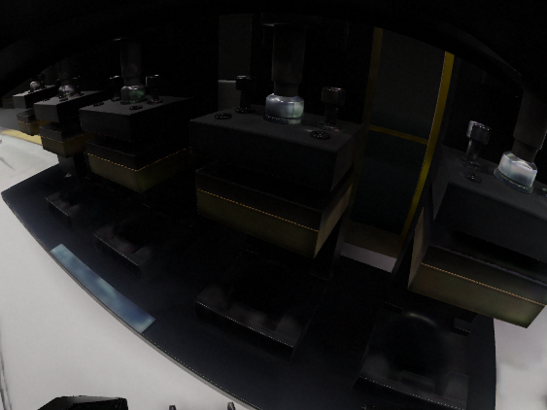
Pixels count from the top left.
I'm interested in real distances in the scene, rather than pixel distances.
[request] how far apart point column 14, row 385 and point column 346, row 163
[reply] 22 cm.
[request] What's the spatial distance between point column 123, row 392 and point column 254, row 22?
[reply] 20 cm.
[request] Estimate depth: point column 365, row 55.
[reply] 11 cm.
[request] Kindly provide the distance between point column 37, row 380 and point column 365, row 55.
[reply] 24 cm.
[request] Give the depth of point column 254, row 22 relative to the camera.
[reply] 12 cm.
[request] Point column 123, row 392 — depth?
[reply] 11 cm.
